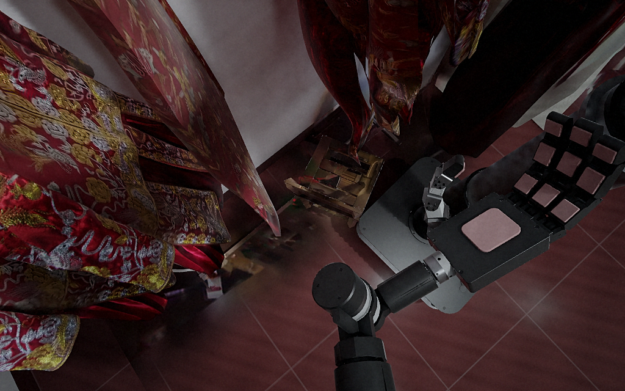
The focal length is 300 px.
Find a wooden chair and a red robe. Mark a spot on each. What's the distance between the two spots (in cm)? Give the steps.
Wooden chair: at (307, 181), depth ~ 150.3 cm
Red robe: at (171, 95), depth ~ 51.7 cm
Gap across the image ~ 24.2 cm
Depth gap = 150.3 - 51.7 = 98.6 cm
Distance = sqrt(gap across the image**2 + depth gap**2) = sqrt(24.2**2 + 98.6**2) = 101.5 cm
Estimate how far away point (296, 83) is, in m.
1.406
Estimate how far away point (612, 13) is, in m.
0.939
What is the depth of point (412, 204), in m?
1.432
